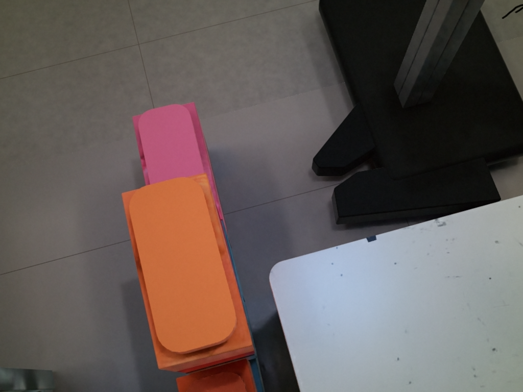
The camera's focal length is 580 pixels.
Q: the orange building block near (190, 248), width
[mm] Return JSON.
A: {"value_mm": 153}
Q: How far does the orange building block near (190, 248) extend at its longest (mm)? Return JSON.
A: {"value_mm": 305}
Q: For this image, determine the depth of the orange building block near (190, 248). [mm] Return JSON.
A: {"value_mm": 935}
